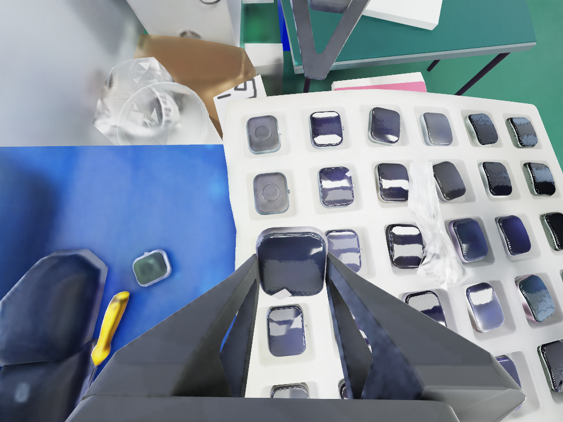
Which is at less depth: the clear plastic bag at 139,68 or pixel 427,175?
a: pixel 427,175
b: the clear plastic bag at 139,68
a
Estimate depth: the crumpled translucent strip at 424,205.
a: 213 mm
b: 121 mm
a
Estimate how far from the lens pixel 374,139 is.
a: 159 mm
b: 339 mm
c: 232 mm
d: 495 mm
c
